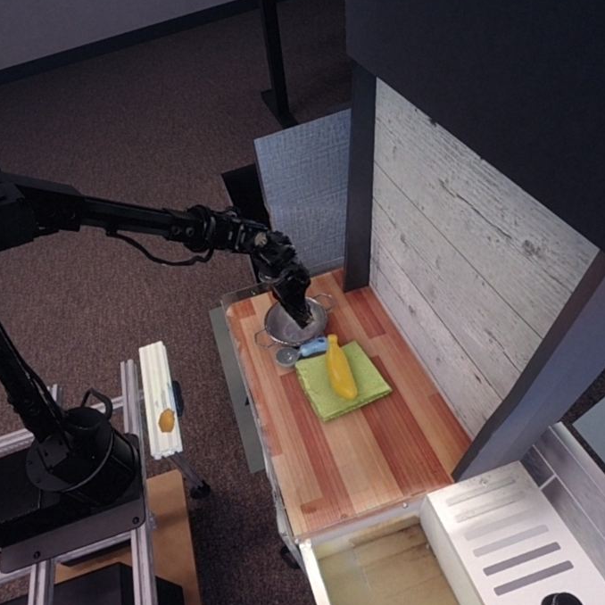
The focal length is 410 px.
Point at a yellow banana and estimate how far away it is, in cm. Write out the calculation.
Pixel: (343, 390)
Endpoints: (327, 339), (348, 399)
Span in pixels = √((348 - 327)² + (399 - 339)²) = 64 px
Physical span ≈ 8.9 cm
Depth = focal length × physical span / span in pixels = 410 × 8.9 / 64 = 57.0 cm
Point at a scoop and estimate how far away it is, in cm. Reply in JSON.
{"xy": [288, 358], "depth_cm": 62.4}
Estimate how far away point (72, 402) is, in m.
1.297
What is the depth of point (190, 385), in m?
1.262
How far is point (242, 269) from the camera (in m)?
1.546
